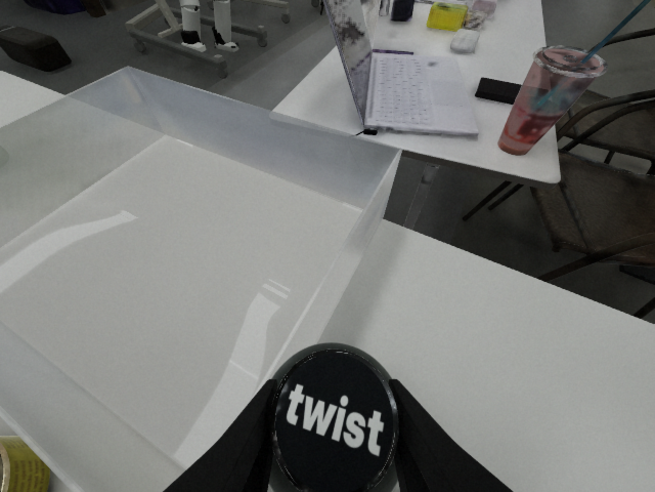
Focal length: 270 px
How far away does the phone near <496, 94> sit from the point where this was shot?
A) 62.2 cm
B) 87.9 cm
A
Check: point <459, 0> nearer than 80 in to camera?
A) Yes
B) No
A
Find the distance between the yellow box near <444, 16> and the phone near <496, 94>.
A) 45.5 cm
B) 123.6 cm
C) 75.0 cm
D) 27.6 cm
A
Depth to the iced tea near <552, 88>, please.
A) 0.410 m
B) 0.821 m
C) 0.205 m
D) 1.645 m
A
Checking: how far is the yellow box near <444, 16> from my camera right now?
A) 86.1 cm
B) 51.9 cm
A
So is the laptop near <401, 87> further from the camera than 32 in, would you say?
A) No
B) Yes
A
